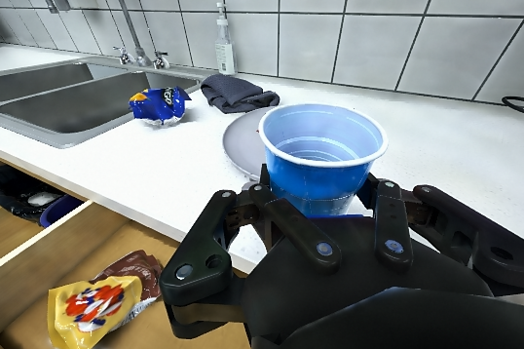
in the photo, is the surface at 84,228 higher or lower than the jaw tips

lower

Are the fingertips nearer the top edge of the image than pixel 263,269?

yes

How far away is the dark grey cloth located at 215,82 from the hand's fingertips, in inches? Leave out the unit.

16.2

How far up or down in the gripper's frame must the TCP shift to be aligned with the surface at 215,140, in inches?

1.4 down

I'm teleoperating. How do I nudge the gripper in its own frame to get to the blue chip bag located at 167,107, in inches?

10.1 to the left / 0.8 up / 10.5 forward

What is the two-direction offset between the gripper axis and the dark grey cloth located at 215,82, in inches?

6.9 to the left / 2.8 up

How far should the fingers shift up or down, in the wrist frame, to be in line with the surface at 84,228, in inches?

6.5 down

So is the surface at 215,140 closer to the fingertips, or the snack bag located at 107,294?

surface at 215,140

